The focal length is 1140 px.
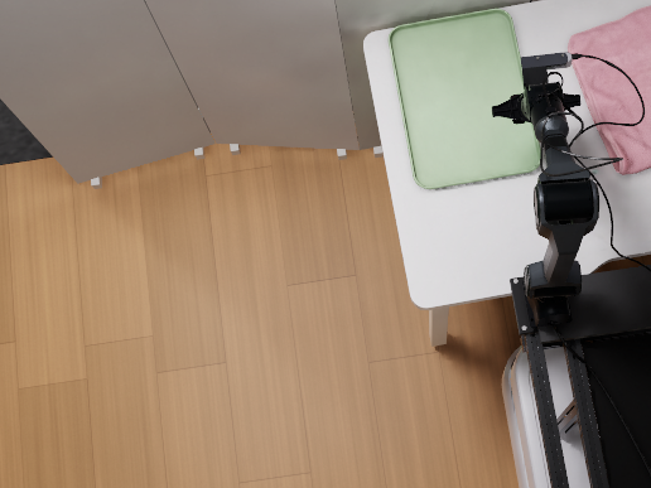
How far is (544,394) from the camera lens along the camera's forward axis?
214.1 cm

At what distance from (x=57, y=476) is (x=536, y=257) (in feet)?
4.773

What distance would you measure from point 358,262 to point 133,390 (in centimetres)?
69.1

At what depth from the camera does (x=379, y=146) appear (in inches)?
122.69

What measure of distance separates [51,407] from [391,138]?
50.37 inches

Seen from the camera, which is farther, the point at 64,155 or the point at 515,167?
the point at 64,155

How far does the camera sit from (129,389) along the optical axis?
3.026 m

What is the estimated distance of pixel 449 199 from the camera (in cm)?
230.8

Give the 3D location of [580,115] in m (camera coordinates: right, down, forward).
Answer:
(0.527, -0.265, 2.333)

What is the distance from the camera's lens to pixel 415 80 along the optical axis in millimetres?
2384

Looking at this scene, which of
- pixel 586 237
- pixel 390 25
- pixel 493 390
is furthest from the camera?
pixel 493 390

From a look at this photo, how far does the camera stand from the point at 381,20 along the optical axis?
2.418 m

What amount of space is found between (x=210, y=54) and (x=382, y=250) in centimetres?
77.0

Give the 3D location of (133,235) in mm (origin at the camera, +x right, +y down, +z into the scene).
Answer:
(-530, -24, 3144)

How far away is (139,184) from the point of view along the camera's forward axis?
125.35 inches

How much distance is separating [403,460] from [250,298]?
1.956 ft

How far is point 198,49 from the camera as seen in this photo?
8.480 ft

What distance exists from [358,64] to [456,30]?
0.939 ft

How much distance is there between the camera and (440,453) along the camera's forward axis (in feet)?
9.536

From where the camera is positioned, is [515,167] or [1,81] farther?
[1,81]

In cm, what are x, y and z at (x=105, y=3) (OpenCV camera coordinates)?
(-45.1, -49.3, 234.5)

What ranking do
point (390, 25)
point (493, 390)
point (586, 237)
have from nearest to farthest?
point (586, 237), point (390, 25), point (493, 390)
